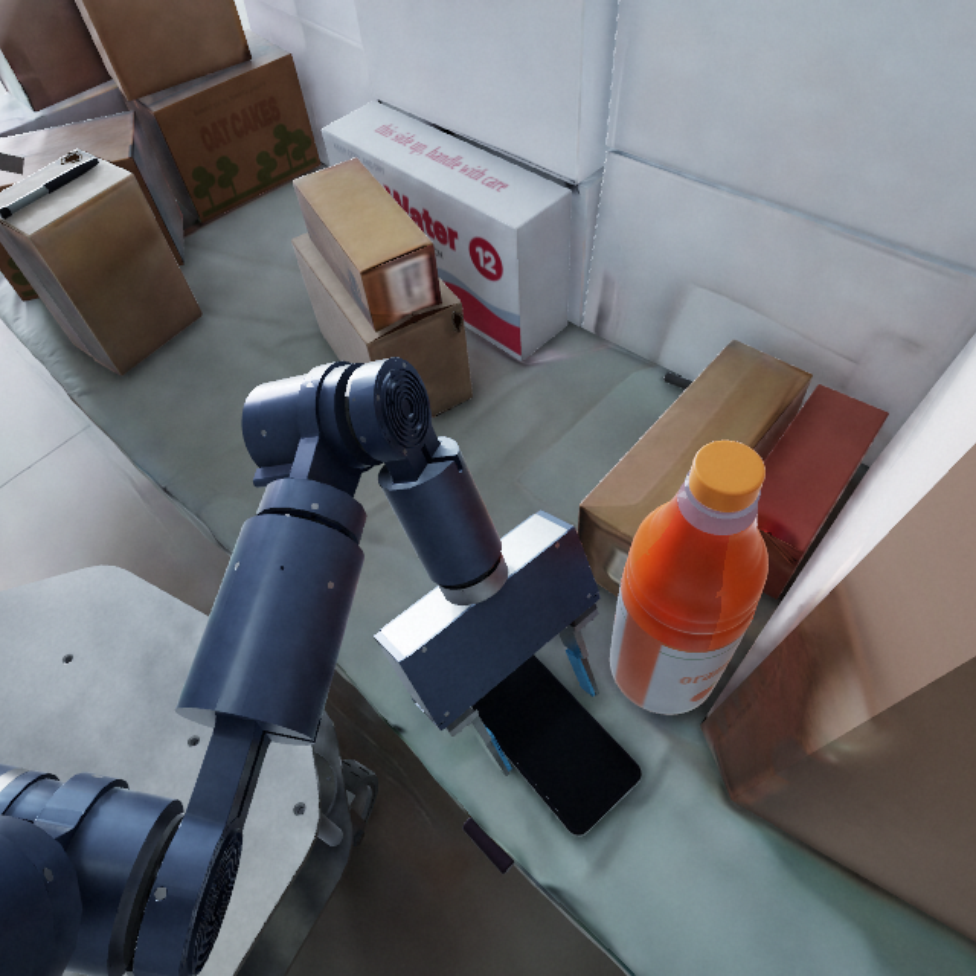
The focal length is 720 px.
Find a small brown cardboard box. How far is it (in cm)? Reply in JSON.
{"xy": [81, 244], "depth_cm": 80.5}
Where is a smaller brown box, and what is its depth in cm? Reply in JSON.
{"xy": [348, 202], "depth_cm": 72.5}
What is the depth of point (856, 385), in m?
0.700
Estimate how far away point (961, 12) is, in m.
0.485
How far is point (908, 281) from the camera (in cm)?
61.3
